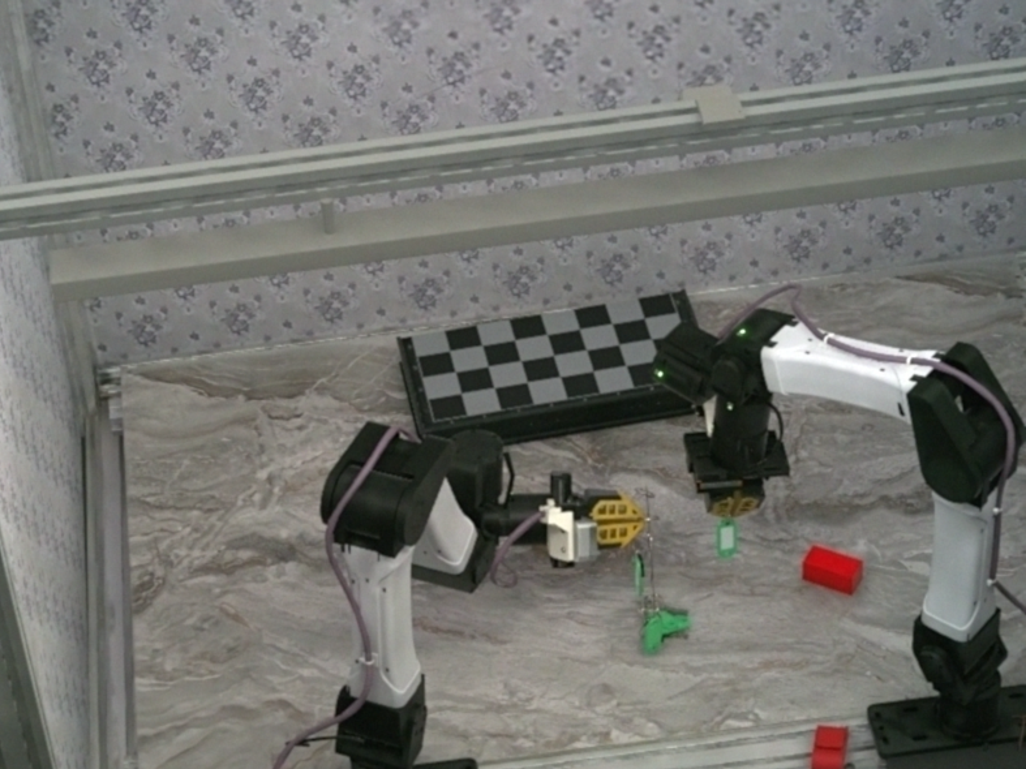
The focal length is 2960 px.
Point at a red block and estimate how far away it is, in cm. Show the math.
Location: (829, 571)
Edge pixels: (803, 560), (862, 579)
Apparent span = sqrt((862 - 803)^2 + (579 - 560)^2) = 62 px
Real span ≈ 6.8 cm
Distance = focal length * real span / apparent span = 2960 * 6.8 / 62 = 324.6 cm
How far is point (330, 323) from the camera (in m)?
3.643
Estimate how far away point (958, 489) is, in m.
2.795
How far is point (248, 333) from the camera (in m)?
3.641
